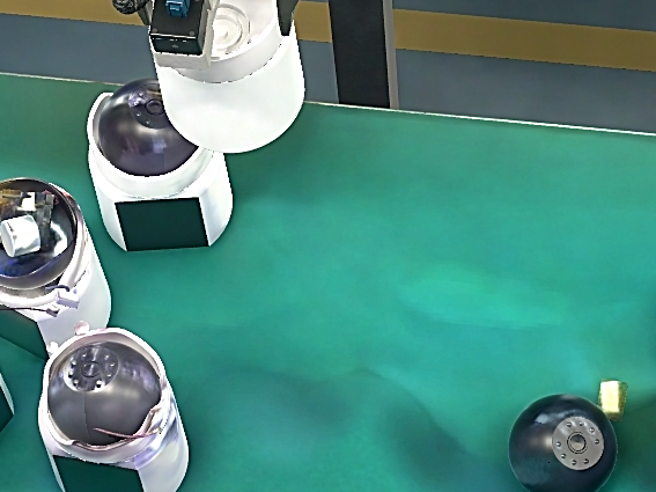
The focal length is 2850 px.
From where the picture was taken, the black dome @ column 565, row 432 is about 6.2 ft away.
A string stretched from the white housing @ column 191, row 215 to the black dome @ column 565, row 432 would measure 1.0 ft.
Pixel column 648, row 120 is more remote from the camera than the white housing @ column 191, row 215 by 3.0 ft.
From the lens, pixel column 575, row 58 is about 9.6 ft away.
